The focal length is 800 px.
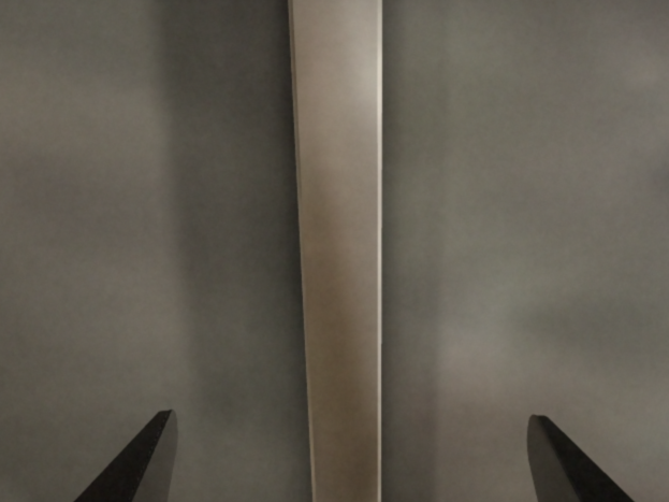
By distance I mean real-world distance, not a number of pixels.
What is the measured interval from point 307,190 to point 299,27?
25 mm

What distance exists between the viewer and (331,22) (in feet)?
0.38

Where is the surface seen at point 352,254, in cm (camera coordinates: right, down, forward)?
(0.3, 0.1, 13.2)

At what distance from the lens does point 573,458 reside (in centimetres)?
9.7

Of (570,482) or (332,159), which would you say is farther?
(332,159)

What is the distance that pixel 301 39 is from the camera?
0.381ft

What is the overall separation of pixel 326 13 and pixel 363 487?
8.9cm

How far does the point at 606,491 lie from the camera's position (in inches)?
3.53

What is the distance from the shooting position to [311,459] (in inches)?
6.00

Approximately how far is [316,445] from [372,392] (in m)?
0.02

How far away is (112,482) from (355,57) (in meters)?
0.07

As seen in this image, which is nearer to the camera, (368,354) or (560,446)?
(560,446)

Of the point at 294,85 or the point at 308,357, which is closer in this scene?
the point at 294,85

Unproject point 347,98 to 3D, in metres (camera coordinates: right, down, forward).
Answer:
(0.002, -0.023, 0.120)

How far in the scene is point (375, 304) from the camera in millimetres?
136

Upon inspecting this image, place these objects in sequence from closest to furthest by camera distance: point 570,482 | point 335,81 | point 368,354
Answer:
1. point 570,482
2. point 335,81
3. point 368,354

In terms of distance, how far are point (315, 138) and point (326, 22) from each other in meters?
0.02

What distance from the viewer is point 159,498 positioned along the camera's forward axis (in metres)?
0.10

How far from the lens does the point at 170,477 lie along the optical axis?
4.23 inches

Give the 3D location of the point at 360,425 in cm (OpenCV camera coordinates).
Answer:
(0.5, 3.2, 14.8)

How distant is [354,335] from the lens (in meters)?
0.14

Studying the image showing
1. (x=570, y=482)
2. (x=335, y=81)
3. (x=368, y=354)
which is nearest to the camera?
(x=570, y=482)
